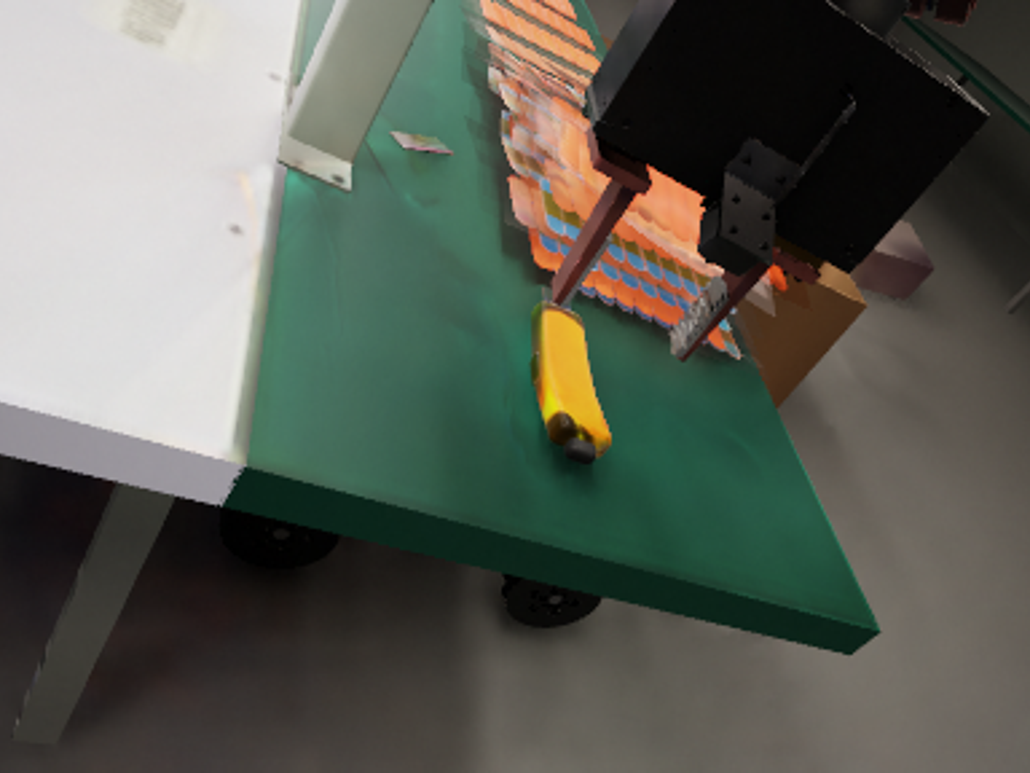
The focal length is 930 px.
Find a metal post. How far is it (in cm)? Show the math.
Pixel: (333, 76)
Endpoints: (308, 61), (385, 95)
Size in pixels = sqrt((385 - 308)^2 + (95 - 61)^2) = 84 px
True size: about 5.1 cm
Distance = focal length * true size / size in pixels = 930 * 5.1 / 84 = 56.5 cm
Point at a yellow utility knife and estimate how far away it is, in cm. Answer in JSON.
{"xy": [567, 355], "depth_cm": 49.8}
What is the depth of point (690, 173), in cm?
38.5
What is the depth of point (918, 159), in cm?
39.0
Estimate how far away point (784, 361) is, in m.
2.071
